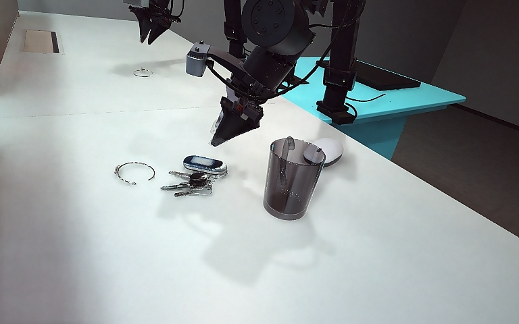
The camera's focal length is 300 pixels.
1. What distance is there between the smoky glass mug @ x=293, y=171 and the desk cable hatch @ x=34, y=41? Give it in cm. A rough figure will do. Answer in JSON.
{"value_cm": 115}
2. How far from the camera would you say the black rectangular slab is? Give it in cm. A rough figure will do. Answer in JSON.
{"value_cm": 116}
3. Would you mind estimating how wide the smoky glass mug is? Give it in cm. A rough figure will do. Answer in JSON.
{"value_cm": 7}
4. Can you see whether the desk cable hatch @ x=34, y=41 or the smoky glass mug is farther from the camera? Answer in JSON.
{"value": "desk cable hatch"}
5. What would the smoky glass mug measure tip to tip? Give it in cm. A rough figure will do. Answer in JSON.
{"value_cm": 12}
